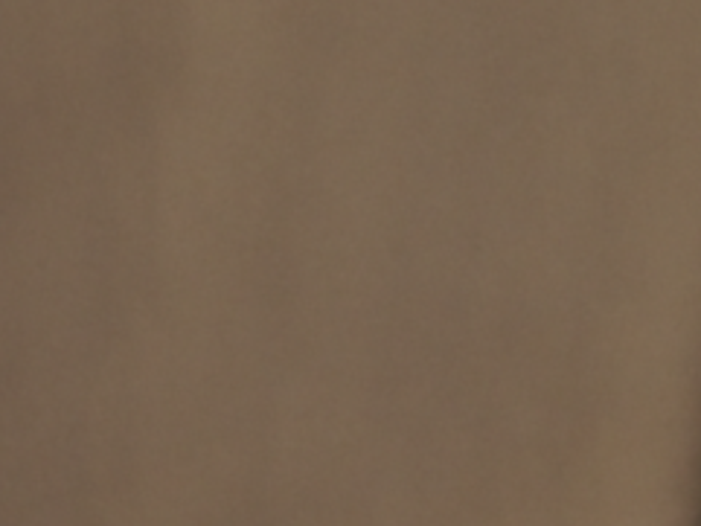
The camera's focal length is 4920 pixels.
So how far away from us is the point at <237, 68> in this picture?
That's 64.0 cm.

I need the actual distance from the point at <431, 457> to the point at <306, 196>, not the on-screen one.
They're about 5.5 cm apart.

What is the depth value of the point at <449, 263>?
That's 67.5 cm.

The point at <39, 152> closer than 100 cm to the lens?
yes

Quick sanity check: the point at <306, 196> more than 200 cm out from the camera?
no

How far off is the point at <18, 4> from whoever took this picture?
It's roughly 62.0 cm from the lens.

